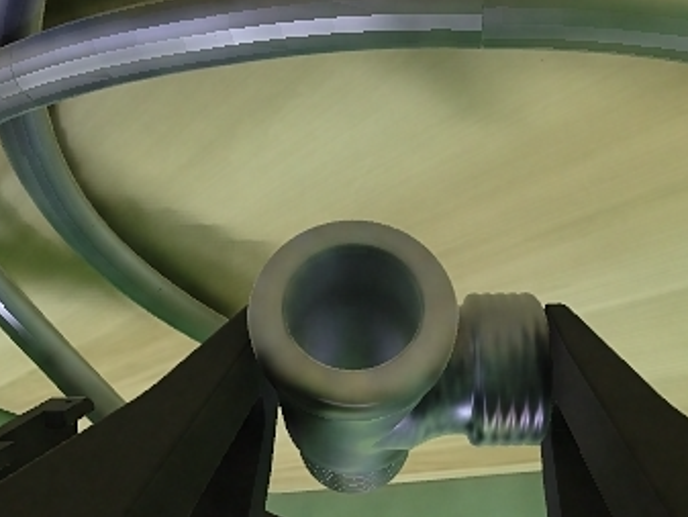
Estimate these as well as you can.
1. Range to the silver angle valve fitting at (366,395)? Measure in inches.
3.6 in, roughly.
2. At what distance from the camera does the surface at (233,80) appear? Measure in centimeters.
Depth: 20.3 cm.
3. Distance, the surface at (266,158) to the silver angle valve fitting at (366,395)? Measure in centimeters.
14.9 cm
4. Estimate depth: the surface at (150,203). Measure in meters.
Looks like 0.271 m.
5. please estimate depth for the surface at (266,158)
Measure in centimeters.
The surface at (266,158) sits about 23.1 cm away.
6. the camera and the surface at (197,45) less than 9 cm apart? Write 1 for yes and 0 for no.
0
